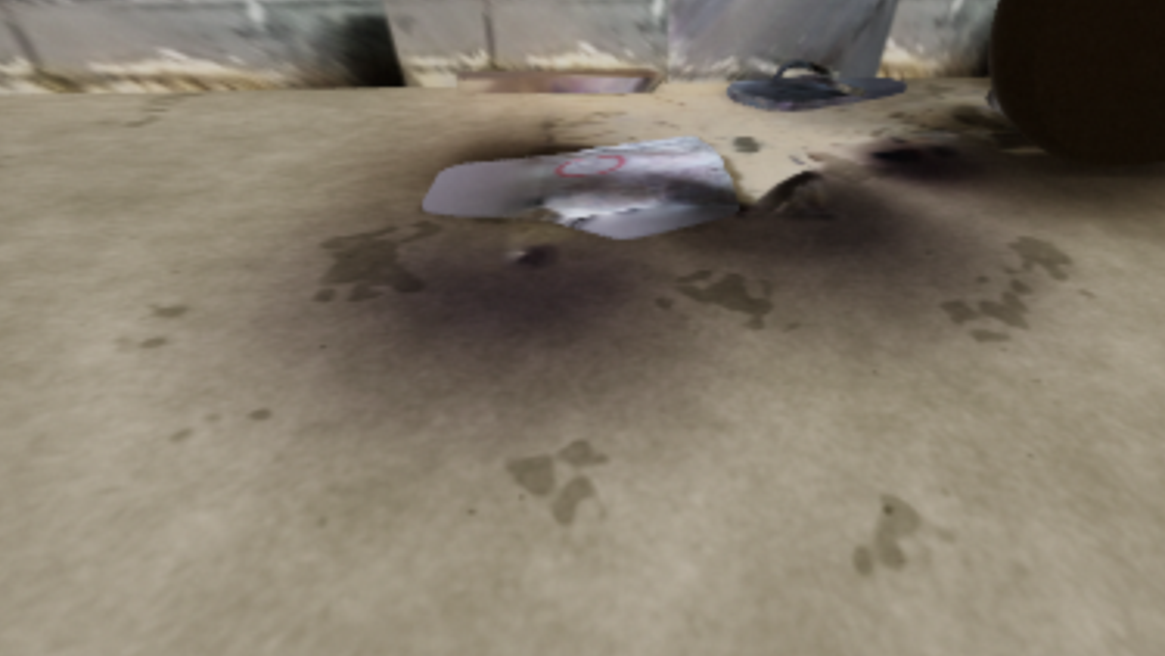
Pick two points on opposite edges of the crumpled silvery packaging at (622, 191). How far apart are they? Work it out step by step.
Physical size ≈ 32.7 cm
Edges: (445, 214), (729, 178)
Apparent size = √((729 − 445)² + (214 − 178)²) = 286 px
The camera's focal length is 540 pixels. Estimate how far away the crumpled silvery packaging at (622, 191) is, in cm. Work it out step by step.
Depth = focal length × physical size ÷ apparent size = 540 × 32.7 ÷ 286 = 61.7 cm
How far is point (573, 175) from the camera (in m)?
0.649
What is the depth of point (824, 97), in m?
0.841
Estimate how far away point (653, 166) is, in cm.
66.8
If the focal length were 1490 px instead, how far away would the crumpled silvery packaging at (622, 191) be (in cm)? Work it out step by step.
Depth = focal length × physical size ÷ apparent size = 1490 × 32.7 ÷ 286 = 170.4 cm
